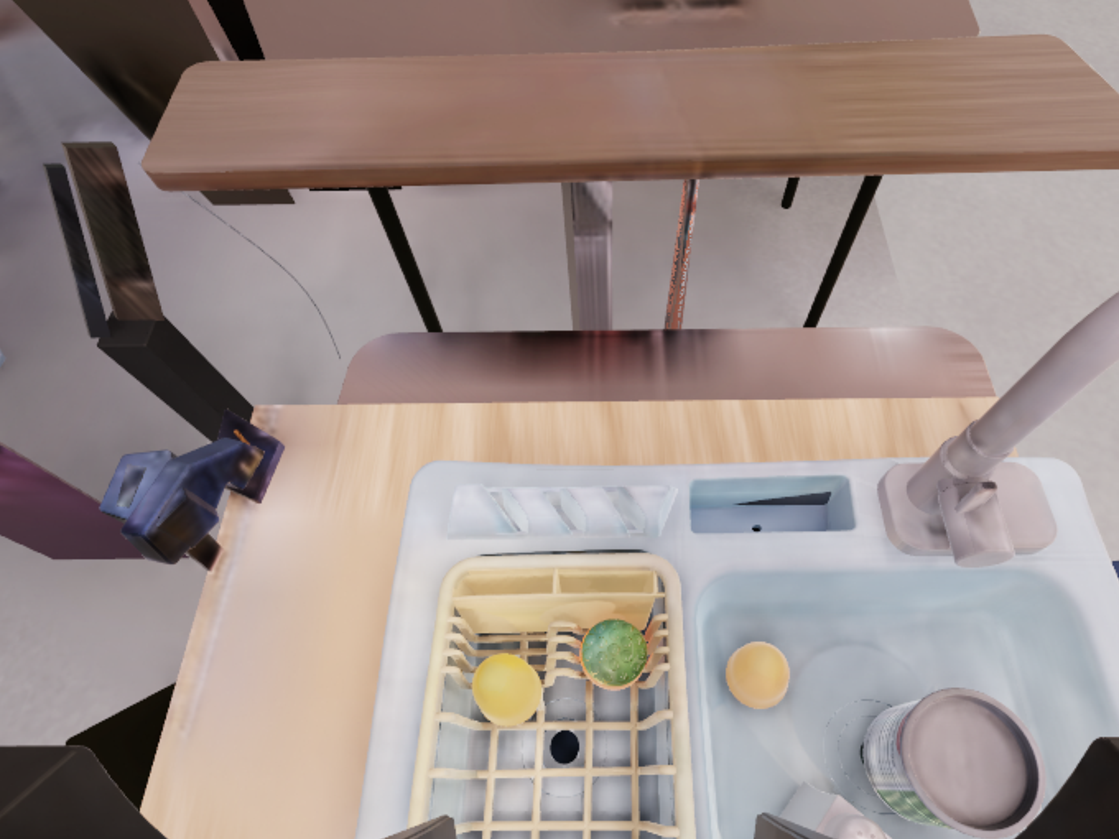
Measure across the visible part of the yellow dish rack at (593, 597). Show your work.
Physical size ~ 12.9 cm
Edges: (414, 767), (690, 762)
Size in pixels = sqrt((690 - 414)**2 + (767 - 762)**2) = 276 px
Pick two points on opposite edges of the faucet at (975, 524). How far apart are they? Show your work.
Physical size ~ 4.1 cm
Edges: (965, 483), (986, 565)
Size in pixels = sqrt((986 - 965)**2 + (565 - 483)**2) = 85 px
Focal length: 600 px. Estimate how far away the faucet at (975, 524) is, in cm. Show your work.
Distance = focal length * physical size / size in pixels = 600 * 4.1 / 85 = 28.9 cm
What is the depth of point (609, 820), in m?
0.326
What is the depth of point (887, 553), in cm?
33.2
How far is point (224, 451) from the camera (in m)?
0.397
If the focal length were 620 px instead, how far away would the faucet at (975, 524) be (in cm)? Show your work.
Distance = focal length * physical size / size in pixels = 620 * 4.1 / 85 = 29.9 cm
